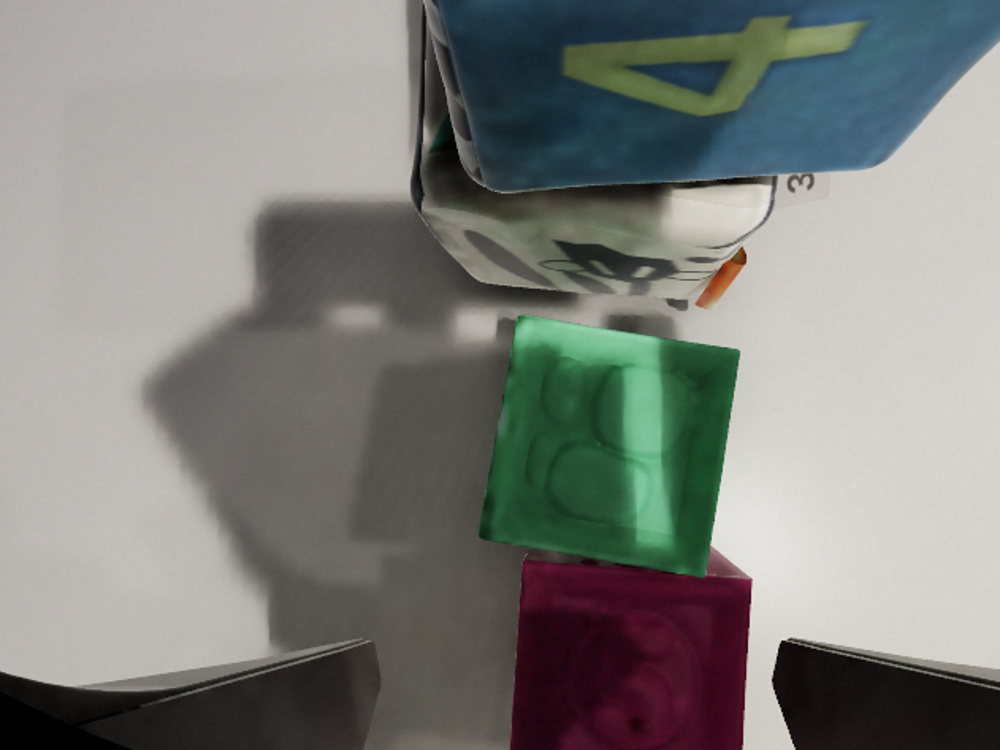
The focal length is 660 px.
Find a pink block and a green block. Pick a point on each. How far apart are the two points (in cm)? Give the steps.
Pink block: at (661, 668), depth ≈ 15.5 cm
Green block: at (650, 470), depth ≈ 15.7 cm
Difference in the image plane ≈ 4.6 cm
Depth difference = 15.7 − 15.5 = 0.2 cm
Distance = √(difference in the image plane² + depth difference²) = √(4.6² + 0.2²) = 4.6 cm
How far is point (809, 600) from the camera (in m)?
0.202
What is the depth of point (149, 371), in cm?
21.9
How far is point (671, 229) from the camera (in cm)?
13.7
